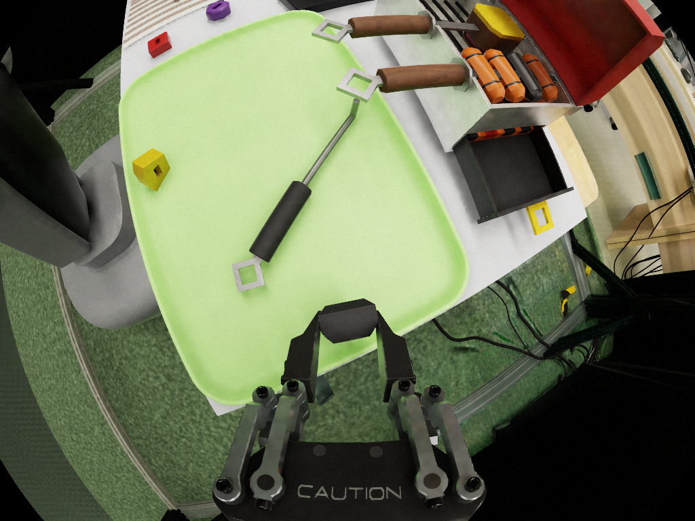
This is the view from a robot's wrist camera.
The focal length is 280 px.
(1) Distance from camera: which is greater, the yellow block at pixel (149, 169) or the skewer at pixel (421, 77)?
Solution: The yellow block
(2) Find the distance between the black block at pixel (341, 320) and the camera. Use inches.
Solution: 6.1in
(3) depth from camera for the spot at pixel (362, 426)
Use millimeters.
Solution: 824mm
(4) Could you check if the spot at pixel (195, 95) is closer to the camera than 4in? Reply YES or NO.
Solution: NO
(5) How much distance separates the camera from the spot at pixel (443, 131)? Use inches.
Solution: 9.1in
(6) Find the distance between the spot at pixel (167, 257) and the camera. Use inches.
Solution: 8.4in
